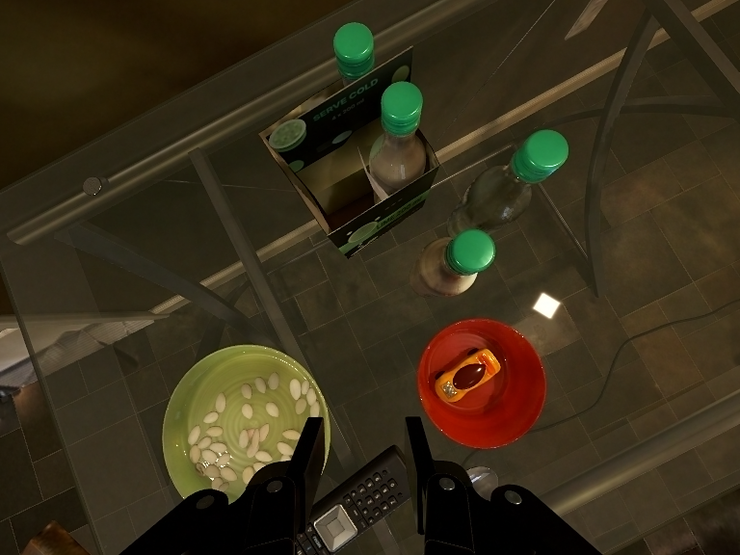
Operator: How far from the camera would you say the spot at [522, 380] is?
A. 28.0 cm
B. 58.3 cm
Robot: A
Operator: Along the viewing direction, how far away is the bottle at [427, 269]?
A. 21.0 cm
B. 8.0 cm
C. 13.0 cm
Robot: A
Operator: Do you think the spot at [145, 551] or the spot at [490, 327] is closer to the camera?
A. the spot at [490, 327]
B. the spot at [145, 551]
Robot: B
